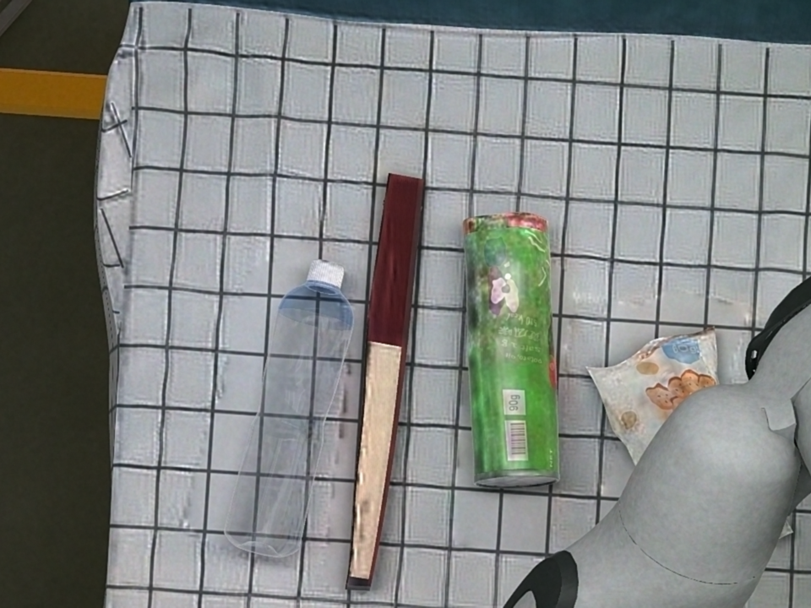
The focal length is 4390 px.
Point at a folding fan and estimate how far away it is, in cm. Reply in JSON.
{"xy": [394, 262], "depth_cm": 343.5}
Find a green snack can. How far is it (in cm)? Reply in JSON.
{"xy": [498, 310], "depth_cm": 337.8}
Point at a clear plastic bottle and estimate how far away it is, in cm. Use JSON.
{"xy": [285, 406], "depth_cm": 336.8}
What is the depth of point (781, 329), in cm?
296.6
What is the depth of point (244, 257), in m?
3.446
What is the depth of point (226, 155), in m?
3.461
